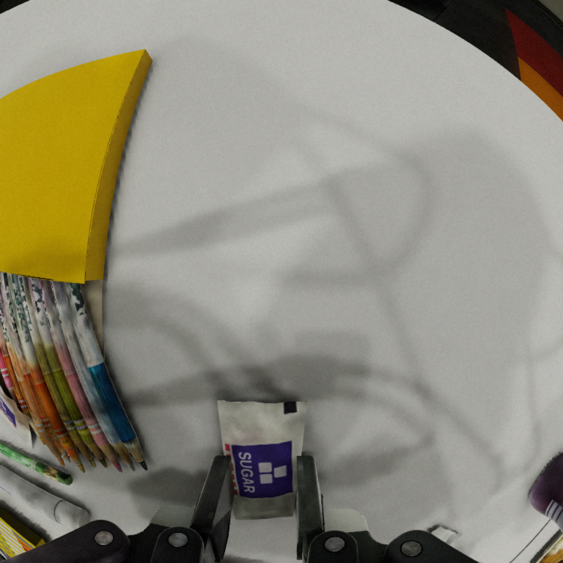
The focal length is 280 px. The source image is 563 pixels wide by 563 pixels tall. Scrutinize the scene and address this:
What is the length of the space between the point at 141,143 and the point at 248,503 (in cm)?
14.6

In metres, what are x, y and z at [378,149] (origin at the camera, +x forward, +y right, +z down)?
(0.087, 0.034, -0.047)

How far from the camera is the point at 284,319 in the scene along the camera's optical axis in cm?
9.0

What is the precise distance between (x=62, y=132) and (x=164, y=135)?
0.046 m

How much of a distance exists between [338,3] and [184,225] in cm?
12.9

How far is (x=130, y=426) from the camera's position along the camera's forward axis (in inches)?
3.44

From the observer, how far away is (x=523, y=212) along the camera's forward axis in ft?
0.289

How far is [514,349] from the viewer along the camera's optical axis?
0.091 metres

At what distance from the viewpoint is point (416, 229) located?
89mm

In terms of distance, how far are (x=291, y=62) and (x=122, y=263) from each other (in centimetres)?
10.0

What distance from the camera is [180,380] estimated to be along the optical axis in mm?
91

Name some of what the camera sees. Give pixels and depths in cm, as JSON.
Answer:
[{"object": "coloured pencil", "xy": [15, 361], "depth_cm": 8.3}, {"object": "sugar packet", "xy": [21, 421], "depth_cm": 8.4}, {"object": "green pencil", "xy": [48, 473], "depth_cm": 8.7}]

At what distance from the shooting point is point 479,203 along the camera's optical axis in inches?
3.46

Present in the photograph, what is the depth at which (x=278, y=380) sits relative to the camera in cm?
9.1

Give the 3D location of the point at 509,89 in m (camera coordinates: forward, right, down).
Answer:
(0.085, 0.118, -0.099)

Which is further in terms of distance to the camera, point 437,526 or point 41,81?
point 437,526
